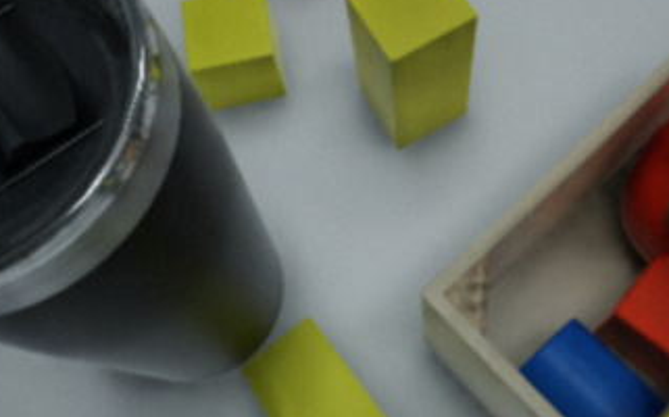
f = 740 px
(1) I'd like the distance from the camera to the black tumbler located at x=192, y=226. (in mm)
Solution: 143 mm
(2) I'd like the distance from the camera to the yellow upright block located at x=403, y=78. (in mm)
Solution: 217 mm
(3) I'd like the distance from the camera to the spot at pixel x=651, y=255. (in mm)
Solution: 215 mm
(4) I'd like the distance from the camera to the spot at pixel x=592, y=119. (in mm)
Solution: 257 mm
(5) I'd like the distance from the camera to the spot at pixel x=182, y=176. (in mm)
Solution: 133 mm
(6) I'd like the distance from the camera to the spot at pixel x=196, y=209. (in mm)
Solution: 143 mm
